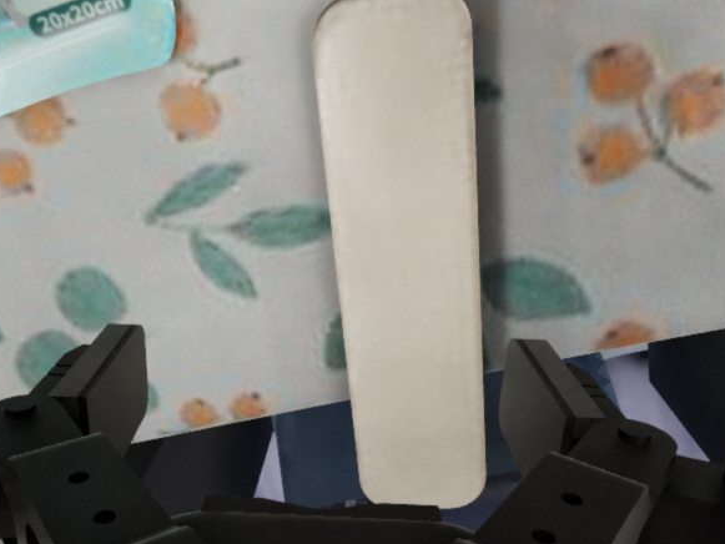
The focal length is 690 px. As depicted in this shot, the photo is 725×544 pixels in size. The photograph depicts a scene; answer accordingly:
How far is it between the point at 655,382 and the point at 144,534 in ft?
2.093

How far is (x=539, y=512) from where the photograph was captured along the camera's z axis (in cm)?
7.9

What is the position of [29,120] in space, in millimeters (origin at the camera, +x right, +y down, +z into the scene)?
(-131, -59, 263)

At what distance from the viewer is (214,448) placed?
500 millimetres

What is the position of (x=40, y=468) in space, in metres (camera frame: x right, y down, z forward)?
(-0.039, 0.024, 0.080)

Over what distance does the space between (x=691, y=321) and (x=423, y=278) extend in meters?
0.112

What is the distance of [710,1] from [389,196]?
123 millimetres

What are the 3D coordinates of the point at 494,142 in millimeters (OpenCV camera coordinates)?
(48, -47, 261)

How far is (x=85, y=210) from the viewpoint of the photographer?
274 mm

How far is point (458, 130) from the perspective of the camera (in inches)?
9.24

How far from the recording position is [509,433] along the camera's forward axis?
0.146 meters

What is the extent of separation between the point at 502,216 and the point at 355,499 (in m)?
0.294

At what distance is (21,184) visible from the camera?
0.271 metres

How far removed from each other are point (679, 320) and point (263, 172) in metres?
0.172

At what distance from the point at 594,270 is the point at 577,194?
1.23 inches

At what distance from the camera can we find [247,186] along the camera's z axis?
0.882ft

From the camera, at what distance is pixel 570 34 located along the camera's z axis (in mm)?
249

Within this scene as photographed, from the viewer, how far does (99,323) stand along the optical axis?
11.39 inches
